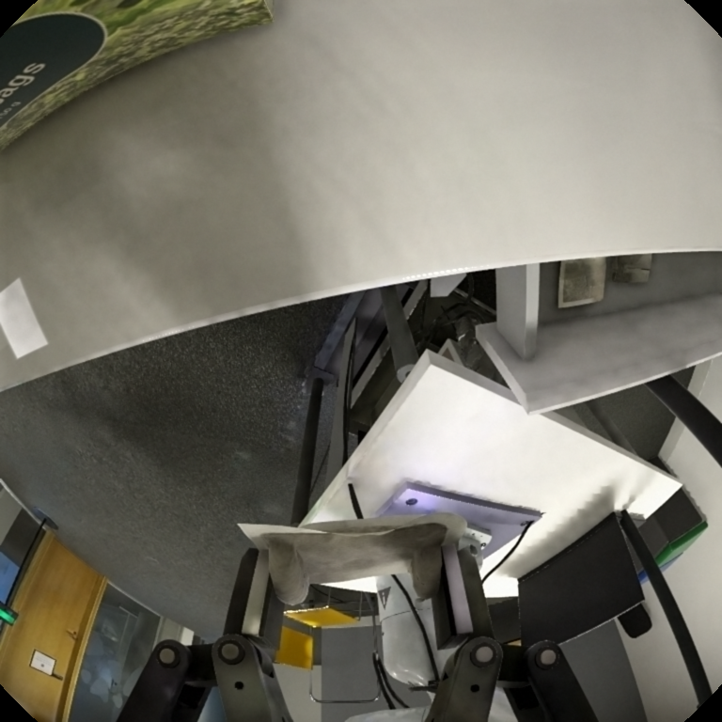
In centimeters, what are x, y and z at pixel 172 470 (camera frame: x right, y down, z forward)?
(-99.8, 58.0, 151.0)

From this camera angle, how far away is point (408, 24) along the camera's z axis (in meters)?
0.083

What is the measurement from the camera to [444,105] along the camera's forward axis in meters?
0.103

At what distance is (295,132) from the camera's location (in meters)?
0.108

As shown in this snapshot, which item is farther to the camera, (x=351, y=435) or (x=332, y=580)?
(x=351, y=435)

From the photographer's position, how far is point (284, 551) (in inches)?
3.35

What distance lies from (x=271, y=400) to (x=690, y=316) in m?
1.300

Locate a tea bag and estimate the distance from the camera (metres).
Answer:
(309, 556), 0.091 metres

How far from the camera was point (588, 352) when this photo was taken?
30.1 centimetres

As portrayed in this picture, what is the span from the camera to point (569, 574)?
0.558 m

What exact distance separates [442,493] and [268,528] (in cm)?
41.3

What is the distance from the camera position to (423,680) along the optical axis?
0.861 feet

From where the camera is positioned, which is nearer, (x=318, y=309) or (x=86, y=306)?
(x=86, y=306)

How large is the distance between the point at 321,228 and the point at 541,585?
0.908 meters

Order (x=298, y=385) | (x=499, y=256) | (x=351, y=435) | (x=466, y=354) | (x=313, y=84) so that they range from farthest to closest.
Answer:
(x=351, y=435), (x=298, y=385), (x=466, y=354), (x=499, y=256), (x=313, y=84)

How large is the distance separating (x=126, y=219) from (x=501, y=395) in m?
0.379

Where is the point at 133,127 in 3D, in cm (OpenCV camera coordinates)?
(-10.0, -10.3, 9.7)

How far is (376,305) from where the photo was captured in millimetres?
1035
